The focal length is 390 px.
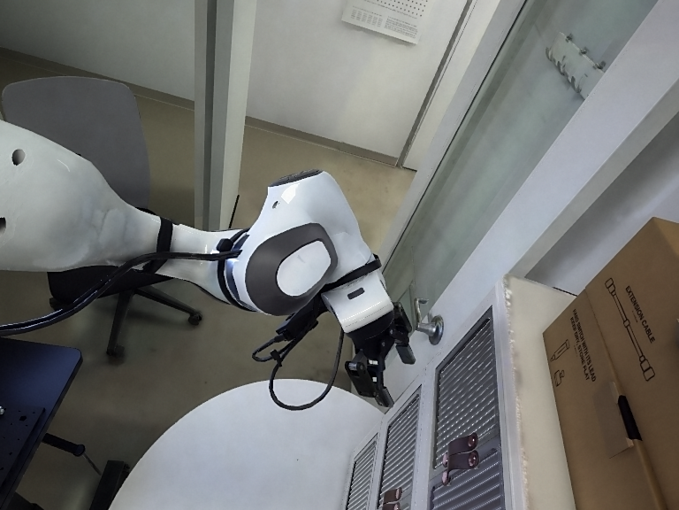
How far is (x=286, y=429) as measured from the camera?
115.8 centimetres

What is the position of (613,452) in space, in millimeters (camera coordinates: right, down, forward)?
(244, 176, 351)

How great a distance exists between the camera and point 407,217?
1791 millimetres

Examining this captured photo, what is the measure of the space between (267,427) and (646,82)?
117.4 cm

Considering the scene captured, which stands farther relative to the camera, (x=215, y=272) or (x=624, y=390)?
(x=215, y=272)

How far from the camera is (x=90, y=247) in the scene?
12.84 inches

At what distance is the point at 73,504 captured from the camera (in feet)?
4.85

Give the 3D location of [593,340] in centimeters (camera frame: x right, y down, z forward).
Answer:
(27.2, 9.1, 42.1)

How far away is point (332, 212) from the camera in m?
0.45

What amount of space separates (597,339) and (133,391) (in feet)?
6.27

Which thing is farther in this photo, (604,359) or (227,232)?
(227,232)

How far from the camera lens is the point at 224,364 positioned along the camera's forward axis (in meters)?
2.00

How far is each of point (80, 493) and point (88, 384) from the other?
0.44m

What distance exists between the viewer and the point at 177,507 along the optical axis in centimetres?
96.7

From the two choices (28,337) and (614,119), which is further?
(28,337)

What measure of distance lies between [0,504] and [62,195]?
0.75 metres

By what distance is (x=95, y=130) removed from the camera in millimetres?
1605

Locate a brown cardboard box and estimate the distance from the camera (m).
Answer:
(587, 419), 0.396 m
